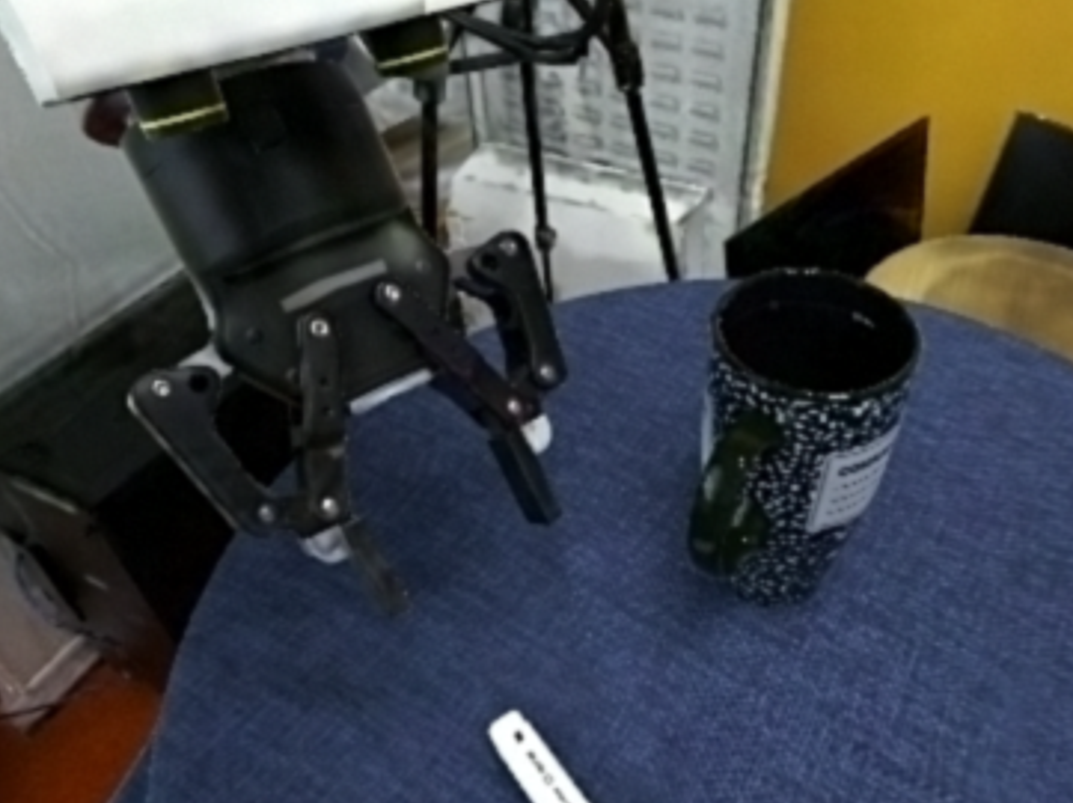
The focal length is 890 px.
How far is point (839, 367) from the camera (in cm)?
42.3
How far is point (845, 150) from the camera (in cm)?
170.9
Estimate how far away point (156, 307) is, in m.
1.04
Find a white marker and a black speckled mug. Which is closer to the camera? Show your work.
White marker: at (545, 795), depth ≈ 36.6 cm
Black speckled mug: at (821, 385), depth ≈ 43.5 cm
Compare the depths: 36.6 < 43.5
Answer: white marker
